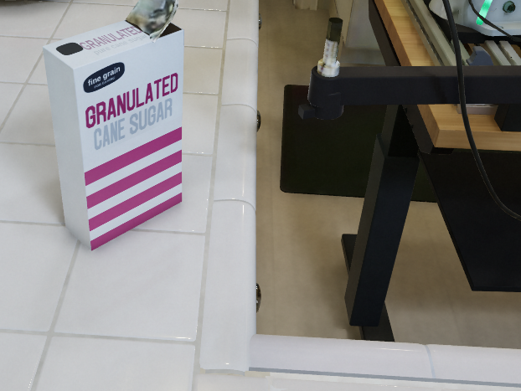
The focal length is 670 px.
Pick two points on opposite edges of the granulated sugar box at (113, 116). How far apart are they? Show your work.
Real span ≈ 10.1 cm
Endpoints: (52, 125), (182, 108)
Span in the image = sqrt((182 - 52)^2 + (125 - 108)^2) = 131 px
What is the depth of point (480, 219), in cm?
135.4
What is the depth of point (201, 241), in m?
0.55
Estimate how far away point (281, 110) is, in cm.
247.0
